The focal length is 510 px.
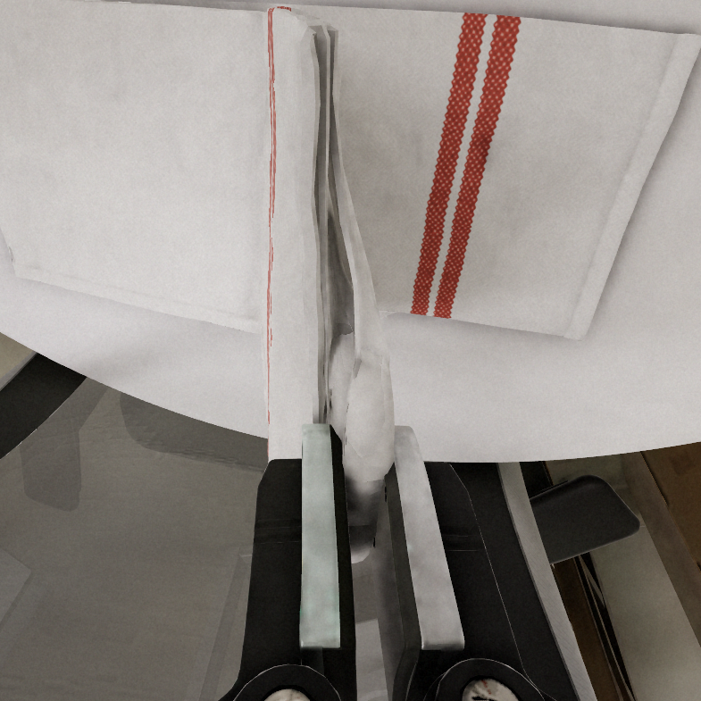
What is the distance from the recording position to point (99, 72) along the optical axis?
0.706ft

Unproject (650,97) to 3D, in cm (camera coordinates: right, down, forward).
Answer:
(12.3, -10.4, 21.9)

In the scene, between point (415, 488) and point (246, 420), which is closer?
point (415, 488)

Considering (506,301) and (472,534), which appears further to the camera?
(506,301)

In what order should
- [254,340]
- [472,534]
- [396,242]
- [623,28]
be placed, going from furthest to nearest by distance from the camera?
1. [254,340]
2. [396,242]
3. [623,28]
4. [472,534]

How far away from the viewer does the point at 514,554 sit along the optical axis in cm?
32.8

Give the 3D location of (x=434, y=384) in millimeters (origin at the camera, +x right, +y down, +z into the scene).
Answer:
(52, 21, 329)

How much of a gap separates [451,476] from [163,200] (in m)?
0.214

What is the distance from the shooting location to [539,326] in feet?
0.907

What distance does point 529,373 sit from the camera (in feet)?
1.043

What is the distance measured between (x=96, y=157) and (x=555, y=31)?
0.688 ft

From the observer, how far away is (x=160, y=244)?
253 mm

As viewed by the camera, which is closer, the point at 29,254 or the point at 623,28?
the point at 623,28

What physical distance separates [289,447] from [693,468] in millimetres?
1126

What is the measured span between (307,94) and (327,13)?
0.181 meters

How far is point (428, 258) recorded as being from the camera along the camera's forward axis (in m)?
0.269

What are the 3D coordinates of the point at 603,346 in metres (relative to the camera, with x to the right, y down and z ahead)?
(0.142, -0.003, 0.302)

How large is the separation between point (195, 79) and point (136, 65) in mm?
27

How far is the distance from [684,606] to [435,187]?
123.5 cm

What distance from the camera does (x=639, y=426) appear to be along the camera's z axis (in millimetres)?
335

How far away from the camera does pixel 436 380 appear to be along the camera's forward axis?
0.327 m

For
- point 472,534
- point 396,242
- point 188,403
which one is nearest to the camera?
point 472,534

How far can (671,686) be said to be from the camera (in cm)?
110.7
